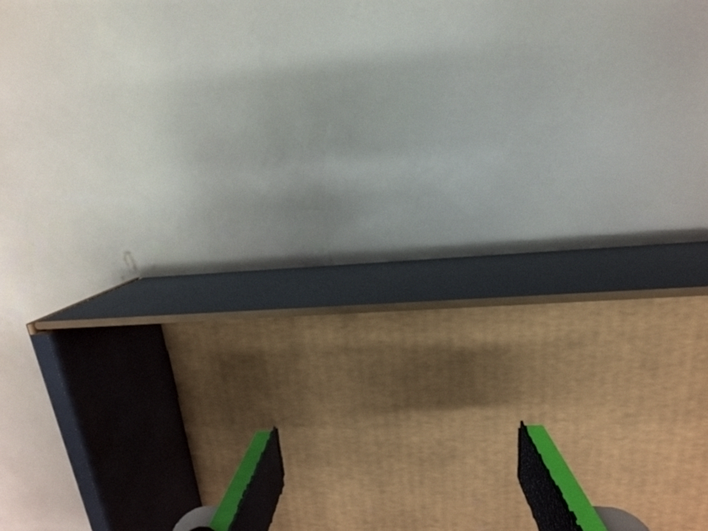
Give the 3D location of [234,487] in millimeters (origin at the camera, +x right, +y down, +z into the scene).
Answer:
(-35, 66, 111)

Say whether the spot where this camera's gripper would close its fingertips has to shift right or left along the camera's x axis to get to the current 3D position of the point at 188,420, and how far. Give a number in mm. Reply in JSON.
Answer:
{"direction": "left", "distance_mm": 98}

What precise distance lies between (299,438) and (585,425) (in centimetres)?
13.2

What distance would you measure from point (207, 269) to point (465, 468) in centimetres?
15.3

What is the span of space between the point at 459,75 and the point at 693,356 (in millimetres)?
150

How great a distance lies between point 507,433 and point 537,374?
32 mm

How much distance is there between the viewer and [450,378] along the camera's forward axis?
169 mm

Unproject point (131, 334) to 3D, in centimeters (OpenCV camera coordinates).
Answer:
(-9.2, 2.8, 15.5)

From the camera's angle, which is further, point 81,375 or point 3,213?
point 3,213

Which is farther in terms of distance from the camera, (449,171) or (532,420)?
(532,420)

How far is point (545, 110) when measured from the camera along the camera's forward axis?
141 millimetres

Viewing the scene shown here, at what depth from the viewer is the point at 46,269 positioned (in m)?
0.177

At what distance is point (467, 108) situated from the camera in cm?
14.3

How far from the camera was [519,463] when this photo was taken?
130 millimetres

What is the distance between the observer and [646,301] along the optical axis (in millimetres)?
153

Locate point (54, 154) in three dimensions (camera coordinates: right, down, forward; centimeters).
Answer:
(-12.9, -4.8, 16.2)

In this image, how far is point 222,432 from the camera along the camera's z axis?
0.187 meters

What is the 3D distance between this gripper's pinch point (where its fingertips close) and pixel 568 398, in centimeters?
8.1

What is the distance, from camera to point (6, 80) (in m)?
0.156

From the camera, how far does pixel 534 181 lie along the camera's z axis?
148mm

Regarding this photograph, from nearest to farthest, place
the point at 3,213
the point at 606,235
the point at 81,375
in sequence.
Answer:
the point at 81,375
the point at 606,235
the point at 3,213

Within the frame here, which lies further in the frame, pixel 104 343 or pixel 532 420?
pixel 532 420

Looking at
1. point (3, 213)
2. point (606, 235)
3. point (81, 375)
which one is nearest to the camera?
point (81, 375)

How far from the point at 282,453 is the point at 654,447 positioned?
0.562 ft

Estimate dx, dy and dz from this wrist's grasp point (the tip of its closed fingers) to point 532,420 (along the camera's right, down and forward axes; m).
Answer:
(0.065, 0.005, 0.024)

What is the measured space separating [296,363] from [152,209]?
93 millimetres

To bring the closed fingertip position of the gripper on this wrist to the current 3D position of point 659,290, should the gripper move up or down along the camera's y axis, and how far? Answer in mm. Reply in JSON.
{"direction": "up", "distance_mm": 58}
